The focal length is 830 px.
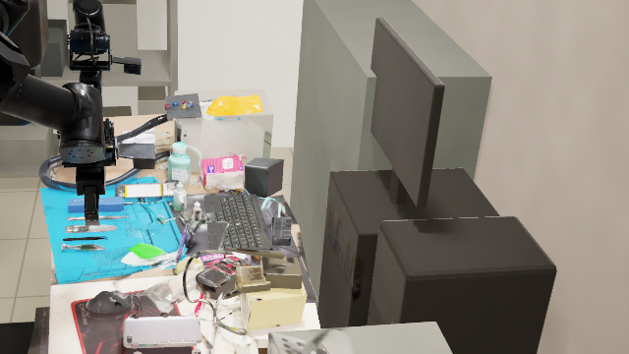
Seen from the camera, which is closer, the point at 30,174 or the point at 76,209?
the point at 76,209

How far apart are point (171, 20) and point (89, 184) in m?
1.892

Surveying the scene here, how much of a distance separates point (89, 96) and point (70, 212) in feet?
2.253

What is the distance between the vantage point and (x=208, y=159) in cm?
227.4

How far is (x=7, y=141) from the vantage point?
3.563 metres

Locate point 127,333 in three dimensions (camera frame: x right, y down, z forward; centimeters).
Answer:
(-36.4, 30.5, 160.6)

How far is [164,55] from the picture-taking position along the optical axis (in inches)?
148.82

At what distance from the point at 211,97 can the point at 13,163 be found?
5.373ft

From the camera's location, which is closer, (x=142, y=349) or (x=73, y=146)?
(x=73, y=146)

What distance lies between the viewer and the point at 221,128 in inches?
89.05

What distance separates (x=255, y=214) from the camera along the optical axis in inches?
82.95

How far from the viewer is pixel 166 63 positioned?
3.690 meters

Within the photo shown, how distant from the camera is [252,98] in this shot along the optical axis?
92.06 inches

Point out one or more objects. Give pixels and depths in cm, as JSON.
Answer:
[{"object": "pale yellow box", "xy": [261, 304], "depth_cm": 168.0}, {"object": "black usb hub", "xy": [280, 236], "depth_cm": 201.0}, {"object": "black mouse", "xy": [115, 300], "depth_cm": 172.2}, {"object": "pale lavender phone", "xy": [179, 331], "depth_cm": 162.3}]

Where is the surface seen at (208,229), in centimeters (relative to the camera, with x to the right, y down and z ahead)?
(-26.1, 13.0, 203.6)

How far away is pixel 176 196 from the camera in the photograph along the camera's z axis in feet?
6.914

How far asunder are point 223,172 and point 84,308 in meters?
0.609
